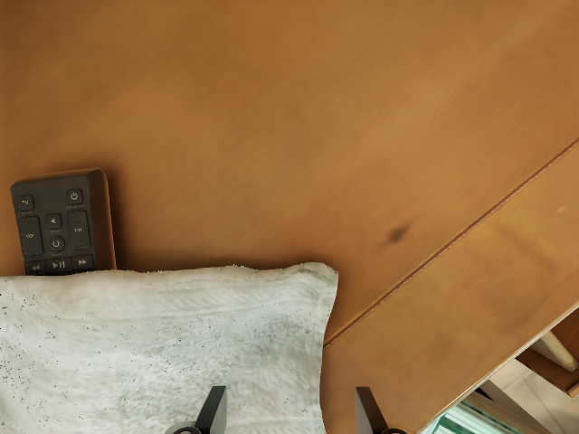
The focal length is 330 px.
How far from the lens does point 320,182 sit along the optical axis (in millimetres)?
204

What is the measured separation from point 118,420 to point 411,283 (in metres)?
0.183

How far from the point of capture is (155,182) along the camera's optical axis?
0.670 feet

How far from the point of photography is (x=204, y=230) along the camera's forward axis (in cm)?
20.5

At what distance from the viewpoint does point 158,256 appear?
206mm

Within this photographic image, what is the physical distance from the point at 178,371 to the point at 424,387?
15.2cm

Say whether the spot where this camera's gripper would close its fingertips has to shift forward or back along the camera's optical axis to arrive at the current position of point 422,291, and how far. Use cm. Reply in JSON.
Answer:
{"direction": "forward", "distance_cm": 3.1}

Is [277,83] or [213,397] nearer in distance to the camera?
[213,397]

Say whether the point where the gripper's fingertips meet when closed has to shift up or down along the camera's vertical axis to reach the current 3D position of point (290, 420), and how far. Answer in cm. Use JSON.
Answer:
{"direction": "down", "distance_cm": 2.4}

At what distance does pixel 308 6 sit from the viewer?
0.660 ft

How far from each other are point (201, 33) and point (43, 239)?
0.491 ft

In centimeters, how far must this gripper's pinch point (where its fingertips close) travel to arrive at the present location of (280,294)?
5.4

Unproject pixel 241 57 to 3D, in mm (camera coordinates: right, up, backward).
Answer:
(-30, 98, -202)

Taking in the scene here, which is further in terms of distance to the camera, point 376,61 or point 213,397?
point 376,61

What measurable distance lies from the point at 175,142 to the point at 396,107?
13.9 centimetres

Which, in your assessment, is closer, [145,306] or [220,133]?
[145,306]

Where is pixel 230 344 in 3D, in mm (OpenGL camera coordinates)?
(-35, -76, -196)

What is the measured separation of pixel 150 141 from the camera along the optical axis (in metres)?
0.204

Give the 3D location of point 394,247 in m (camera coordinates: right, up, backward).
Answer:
(0.066, -0.019, -0.206)

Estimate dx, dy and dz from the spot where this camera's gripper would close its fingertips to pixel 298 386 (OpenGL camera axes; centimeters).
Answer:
(0.5, -0.3, -1.7)

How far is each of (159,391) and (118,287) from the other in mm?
68

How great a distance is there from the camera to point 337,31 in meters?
0.202

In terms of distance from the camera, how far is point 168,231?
0.674 ft

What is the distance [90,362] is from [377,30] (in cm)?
24.7

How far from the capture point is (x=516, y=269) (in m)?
0.206
